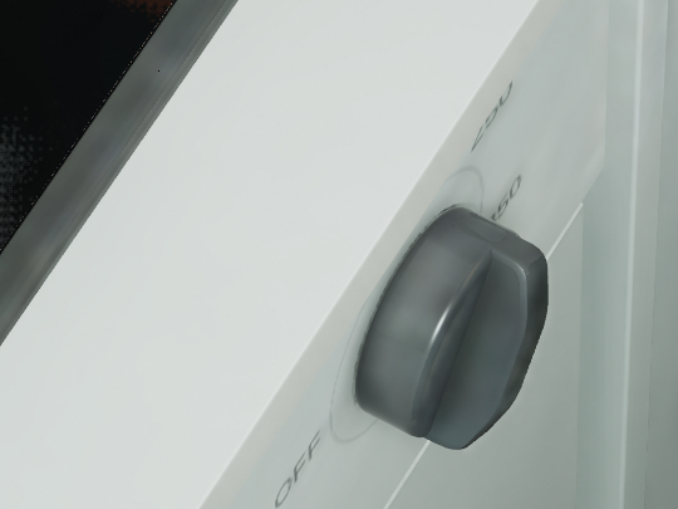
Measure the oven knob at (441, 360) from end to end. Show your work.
Physical size ≈ 3.9 cm
Opposite edges: (406, 433), (508, 228)
Size in the image = √((508 − 406)² + (433 − 228)²) = 229 px
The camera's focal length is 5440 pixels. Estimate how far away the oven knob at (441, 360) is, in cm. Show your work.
Depth = focal length × physical size ÷ size in the image = 5440 × 3.9 ÷ 229 = 92.6 cm
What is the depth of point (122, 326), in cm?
86.5
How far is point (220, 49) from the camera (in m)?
0.889
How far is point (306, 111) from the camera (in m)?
0.883
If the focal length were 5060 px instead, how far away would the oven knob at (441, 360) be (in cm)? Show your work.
Depth = focal length × physical size ÷ size in the image = 5060 × 3.9 ÷ 229 = 86.2 cm
